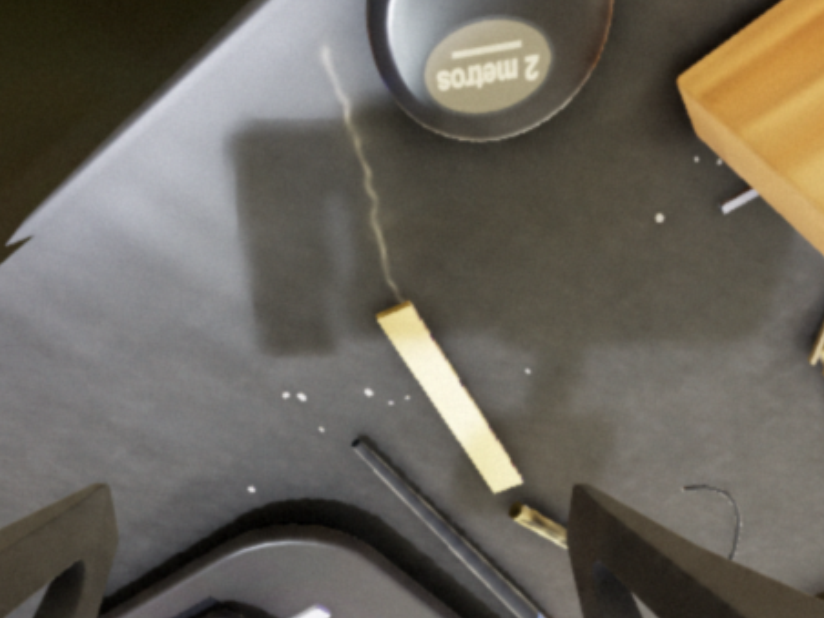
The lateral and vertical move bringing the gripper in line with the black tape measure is three centimetres right and nine centimetres up.
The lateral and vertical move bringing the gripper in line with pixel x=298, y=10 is one centimetre left and nine centimetres up.
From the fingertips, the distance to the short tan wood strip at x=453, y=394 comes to nine centimetres.
